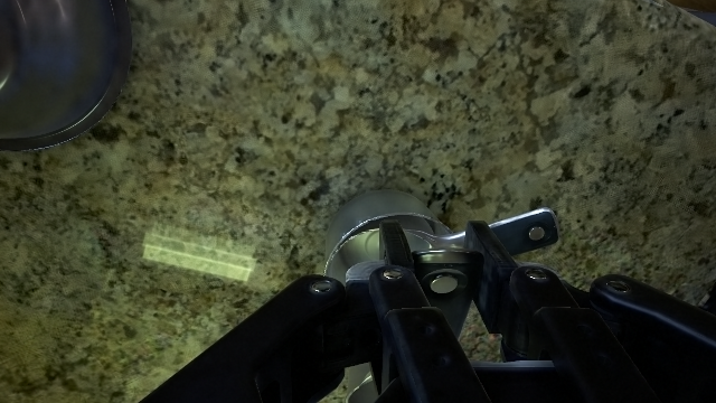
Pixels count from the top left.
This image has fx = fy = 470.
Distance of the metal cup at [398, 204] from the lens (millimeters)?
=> 277 millimeters.
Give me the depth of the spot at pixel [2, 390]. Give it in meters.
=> 0.329 meters.
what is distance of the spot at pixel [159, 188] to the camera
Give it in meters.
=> 0.284 meters.
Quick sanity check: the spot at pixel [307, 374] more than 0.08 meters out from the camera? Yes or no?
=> Yes.
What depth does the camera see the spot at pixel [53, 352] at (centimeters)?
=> 32.2 centimeters.
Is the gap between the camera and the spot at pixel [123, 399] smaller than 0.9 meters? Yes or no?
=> Yes.
